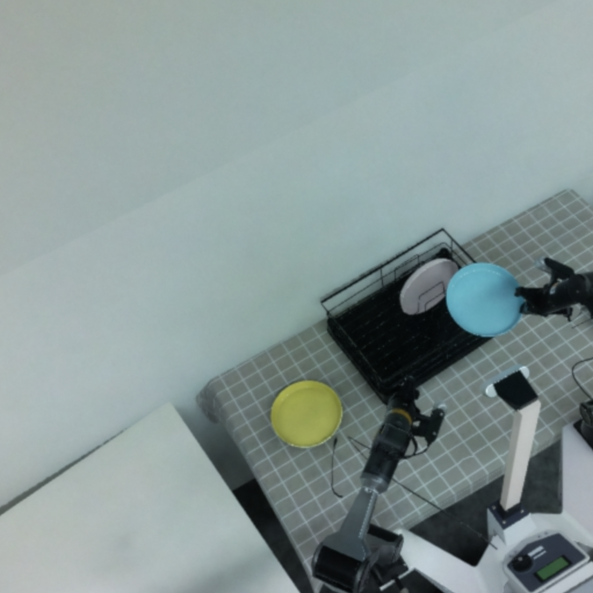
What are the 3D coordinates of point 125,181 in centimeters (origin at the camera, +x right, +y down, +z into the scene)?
(-32.2, -21.7, 145.2)

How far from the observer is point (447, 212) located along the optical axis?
2.049 metres

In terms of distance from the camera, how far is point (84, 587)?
1832mm

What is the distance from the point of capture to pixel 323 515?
1.830 meters

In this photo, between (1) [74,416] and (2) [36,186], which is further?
(1) [74,416]

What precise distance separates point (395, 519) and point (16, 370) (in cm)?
92.8

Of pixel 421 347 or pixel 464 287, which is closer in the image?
pixel 464 287

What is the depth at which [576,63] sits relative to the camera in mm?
1844

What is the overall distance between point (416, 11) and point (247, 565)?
1.275 meters

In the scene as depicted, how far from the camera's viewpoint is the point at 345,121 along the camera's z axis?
1.613 meters

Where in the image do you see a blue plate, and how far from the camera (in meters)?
(492, 311), 1.797 meters

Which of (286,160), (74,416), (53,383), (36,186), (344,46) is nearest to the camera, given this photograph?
(36,186)

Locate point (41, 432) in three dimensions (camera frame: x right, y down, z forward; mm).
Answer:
(-630, 335, 1897)

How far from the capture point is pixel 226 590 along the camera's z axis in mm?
1774

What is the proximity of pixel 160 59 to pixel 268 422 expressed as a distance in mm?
1014

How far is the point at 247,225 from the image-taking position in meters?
1.706

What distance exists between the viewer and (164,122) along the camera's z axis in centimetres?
139.5

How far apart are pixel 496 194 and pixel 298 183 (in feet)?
2.238

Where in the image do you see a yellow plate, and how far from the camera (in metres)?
(294, 420), 1.969 metres
